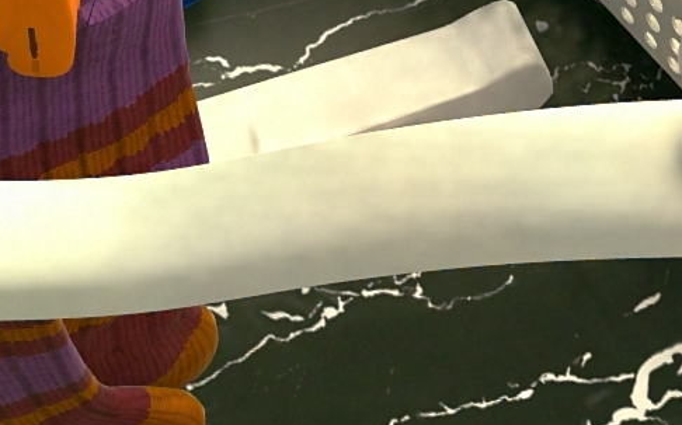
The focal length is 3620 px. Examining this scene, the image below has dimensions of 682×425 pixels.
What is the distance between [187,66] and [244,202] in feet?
0.535

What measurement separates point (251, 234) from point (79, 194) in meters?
0.033

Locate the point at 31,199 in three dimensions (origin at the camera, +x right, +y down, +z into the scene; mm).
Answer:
(-52, -2, 609)

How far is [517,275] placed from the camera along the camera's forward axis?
3.656 feet

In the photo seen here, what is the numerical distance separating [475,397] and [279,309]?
0.065 m

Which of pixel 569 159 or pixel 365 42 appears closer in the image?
pixel 569 159

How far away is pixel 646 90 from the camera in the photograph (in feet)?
3.776

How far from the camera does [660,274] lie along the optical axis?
1119mm

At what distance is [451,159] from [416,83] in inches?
20.88

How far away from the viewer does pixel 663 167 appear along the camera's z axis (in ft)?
1.915

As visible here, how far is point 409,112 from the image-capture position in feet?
3.656

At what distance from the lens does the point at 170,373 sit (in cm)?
85.5

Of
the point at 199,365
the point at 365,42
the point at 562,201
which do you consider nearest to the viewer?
the point at 562,201

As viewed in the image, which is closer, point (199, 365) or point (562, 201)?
point (562, 201)

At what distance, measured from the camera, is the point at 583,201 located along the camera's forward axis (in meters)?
0.584

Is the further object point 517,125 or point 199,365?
point 199,365

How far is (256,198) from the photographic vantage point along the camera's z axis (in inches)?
23.55

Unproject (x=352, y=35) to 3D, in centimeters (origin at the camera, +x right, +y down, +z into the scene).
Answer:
(0.4, -5.6, 115.2)

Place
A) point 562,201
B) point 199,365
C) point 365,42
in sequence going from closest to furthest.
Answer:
point 562,201
point 199,365
point 365,42

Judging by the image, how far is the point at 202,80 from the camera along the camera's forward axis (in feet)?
3.740

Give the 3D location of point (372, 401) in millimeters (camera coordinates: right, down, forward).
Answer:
(9, 57, 1089)

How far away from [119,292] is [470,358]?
0.499 m

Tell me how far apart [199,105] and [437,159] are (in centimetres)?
52.3
